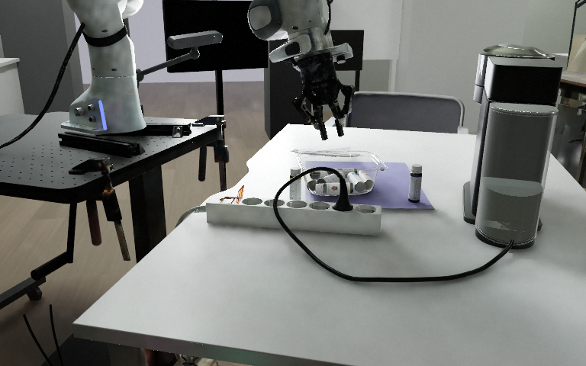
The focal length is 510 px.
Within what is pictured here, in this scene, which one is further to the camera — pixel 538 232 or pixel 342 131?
pixel 342 131

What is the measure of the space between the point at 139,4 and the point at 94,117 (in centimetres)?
31.8

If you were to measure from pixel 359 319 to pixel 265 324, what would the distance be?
0.401 ft

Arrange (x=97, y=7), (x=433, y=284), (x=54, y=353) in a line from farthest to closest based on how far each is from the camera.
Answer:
(x=54, y=353), (x=97, y=7), (x=433, y=284)

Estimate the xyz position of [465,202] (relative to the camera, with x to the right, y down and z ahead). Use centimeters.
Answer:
(34.8, 3.9, 103.7)

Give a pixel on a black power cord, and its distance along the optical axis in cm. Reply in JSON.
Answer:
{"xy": [394, 279], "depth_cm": 74.3}

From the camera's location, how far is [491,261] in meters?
0.802

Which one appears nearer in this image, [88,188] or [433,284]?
[433,284]

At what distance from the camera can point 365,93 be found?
2.202 meters

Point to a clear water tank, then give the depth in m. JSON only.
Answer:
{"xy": [528, 126], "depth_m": 0.796}

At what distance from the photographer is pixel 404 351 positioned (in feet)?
1.986

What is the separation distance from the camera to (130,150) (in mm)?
1230

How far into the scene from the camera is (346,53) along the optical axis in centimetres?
110.6

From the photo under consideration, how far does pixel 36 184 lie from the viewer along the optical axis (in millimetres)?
1047

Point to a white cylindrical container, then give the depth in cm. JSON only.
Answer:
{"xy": [415, 191], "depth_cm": 104.6}

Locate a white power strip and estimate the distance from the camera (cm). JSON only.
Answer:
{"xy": [362, 224], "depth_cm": 90.7}

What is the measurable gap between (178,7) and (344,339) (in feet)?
5.269

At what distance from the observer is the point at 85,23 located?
122.0cm

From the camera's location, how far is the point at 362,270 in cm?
79.1

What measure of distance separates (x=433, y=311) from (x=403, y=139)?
0.952m

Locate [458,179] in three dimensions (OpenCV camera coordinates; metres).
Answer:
(0.390, -0.008, 1.211)
